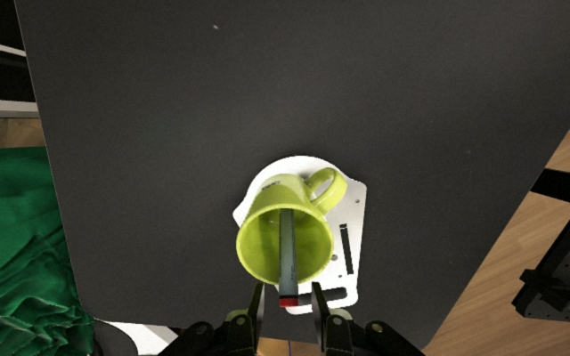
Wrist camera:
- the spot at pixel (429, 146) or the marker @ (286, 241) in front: The marker @ (286, 241).
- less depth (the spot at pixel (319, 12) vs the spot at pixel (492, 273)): The spot at pixel (319, 12).
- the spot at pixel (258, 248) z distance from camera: 19 cm.
